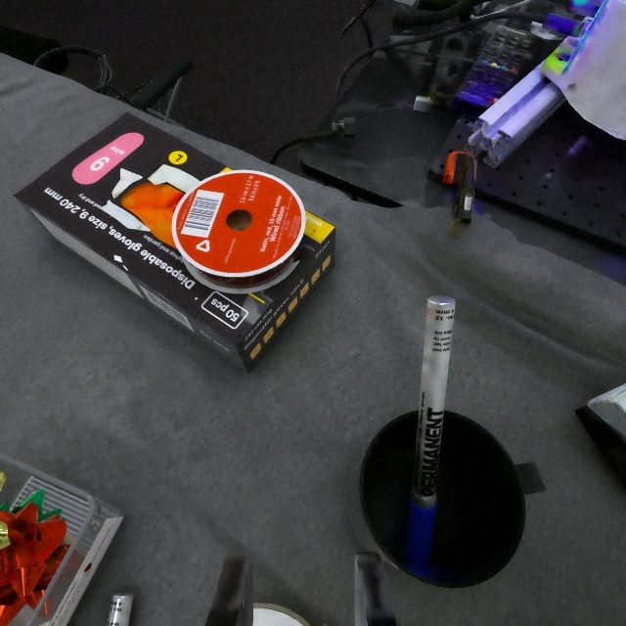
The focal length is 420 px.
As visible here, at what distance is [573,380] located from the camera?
348 mm

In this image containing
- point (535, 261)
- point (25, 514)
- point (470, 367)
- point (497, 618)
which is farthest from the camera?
point (535, 261)

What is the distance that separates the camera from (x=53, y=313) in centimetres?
36.8

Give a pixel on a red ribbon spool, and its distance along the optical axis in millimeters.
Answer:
[234,207], 320 millimeters

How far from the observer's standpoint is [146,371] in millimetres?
346

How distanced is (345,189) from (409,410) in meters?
0.246

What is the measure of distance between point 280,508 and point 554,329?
0.275m

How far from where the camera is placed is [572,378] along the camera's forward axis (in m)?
0.348

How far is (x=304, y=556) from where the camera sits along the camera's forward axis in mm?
289

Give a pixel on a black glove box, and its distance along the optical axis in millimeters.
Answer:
(126,232), 337 millimeters

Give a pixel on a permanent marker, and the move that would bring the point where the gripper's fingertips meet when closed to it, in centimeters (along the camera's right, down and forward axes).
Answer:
(440, 317), offset (6.2, -7.2, 8.2)

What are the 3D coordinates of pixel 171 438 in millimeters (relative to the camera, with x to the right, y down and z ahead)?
(-109, 97, 324)

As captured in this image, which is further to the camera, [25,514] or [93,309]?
[93,309]

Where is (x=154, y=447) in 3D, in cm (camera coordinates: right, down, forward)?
(-12.0, 10.1, 31.6)

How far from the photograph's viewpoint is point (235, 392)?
34.0cm

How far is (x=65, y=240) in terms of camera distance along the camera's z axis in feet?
1.216

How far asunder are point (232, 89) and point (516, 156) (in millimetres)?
1441

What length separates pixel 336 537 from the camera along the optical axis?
0.966 feet

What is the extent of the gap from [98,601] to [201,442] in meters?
0.115

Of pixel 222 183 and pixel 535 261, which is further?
pixel 535 261
